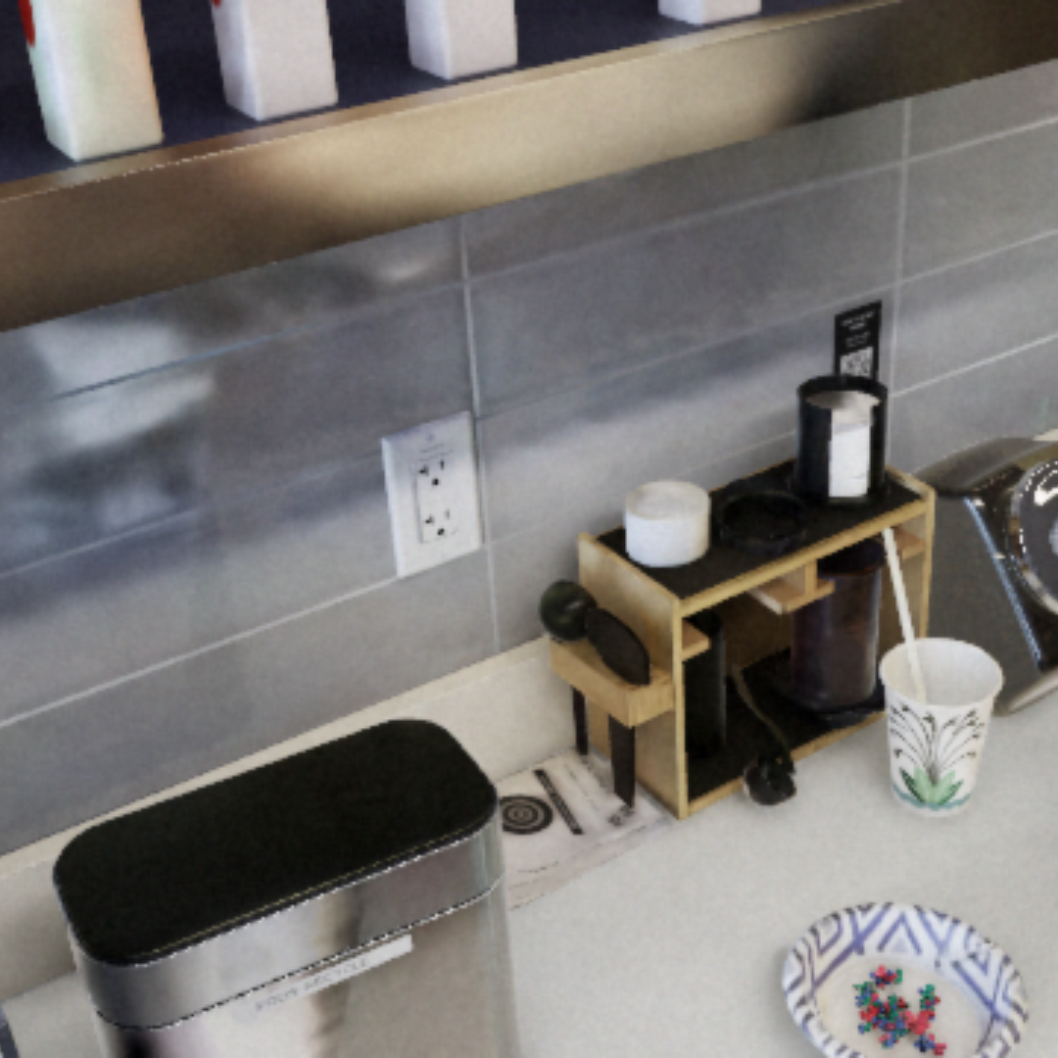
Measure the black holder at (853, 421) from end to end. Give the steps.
Physical span: about 10.9 cm
Edge pixels: (839, 373), (839, 510)
Span in pixels = 510 - 373 = 137 px
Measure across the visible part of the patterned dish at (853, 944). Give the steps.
Physical span: about 14.9 cm
Edge pixels: (784, 980), (1022, 980)
Span in pixels = 1022 - 784 = 238 px
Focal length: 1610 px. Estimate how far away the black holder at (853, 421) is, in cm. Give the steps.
Distance from the camera = focal length * physical span / span in pixels = 1610 * 10.9 / 137 = 128.1 cm
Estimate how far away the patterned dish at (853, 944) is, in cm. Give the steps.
Distance from the camera = focal length * physical span / span in pixels = 1610 * 14.9 / 238 = 100.8 cm
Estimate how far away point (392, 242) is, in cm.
104.4
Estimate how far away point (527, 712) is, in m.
1.256
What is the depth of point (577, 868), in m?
1.178
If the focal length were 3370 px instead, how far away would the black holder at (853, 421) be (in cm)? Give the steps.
Distance from the camera = focal length * physical span / span in pixels = 3370 * 10.9 / 137 = 268.1 cm
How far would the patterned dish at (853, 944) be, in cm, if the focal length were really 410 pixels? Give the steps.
Distance from the camera = focal length * physical span / span in pixels = 410 * 14.9 / 238 = 25.7 cm
